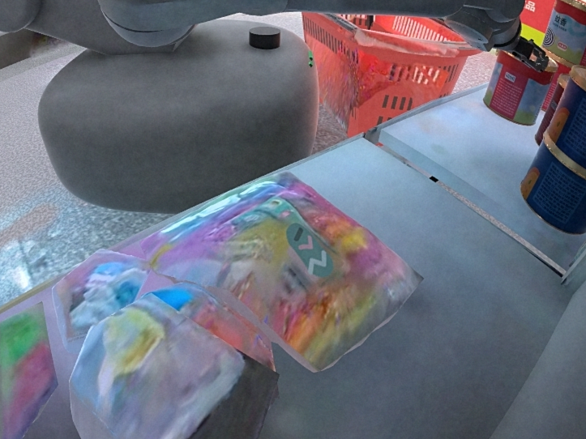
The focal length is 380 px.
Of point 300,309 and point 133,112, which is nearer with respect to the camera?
point 300,309

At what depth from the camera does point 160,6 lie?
22.7 cm

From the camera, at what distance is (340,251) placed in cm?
36.7

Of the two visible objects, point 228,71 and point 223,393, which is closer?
point 223,393

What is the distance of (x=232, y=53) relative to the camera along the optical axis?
0.632m

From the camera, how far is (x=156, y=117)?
1.699 feet

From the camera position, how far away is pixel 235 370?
25.2 centimetres

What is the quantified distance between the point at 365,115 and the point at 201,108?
1.364ft

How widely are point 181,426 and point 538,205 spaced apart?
529 millimetres

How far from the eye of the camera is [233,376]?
0.248 metres

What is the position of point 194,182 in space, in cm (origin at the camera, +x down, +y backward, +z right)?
(-5.8, -57.9, -15.2)

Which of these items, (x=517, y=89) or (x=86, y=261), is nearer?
(x=86, y=261)

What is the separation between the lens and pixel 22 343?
0.282 meters

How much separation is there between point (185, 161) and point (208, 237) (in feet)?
0.724

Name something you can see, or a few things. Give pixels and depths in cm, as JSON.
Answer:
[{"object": "large colourful bag", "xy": [332, 279], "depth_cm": 34.3}]

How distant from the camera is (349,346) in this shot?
303 mm

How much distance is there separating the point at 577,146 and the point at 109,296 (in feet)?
1.866

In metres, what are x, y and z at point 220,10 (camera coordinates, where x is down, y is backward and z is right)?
(-0.162, -0.264, -0.055)
